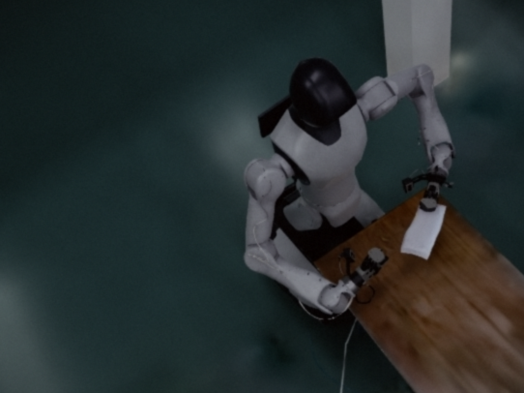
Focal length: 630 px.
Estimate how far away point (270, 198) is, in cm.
212.8
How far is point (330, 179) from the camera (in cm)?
216.2
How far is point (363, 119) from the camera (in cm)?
213.1
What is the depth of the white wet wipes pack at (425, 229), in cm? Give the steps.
Real size ≈ 10.6 cm
Edges: (411, 224), (437, 235)
Size in the image = √((437 − 411)² + (235 − 224)²) = 28 px
Distance from the camera = focal length × real size ÷ size in the image = 630 × 10.6 ÷ 28 = 238.5 cm
